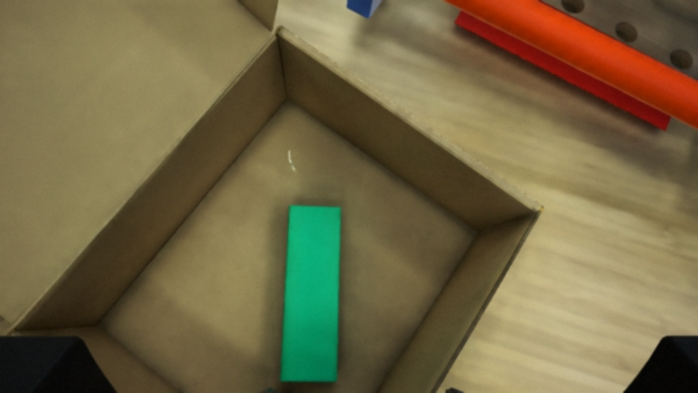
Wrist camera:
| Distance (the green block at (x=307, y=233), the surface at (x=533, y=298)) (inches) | 5.4 |
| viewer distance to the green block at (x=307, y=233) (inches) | 9.6 |
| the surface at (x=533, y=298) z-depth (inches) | 10.4 |
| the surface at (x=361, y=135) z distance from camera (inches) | 10.0 |
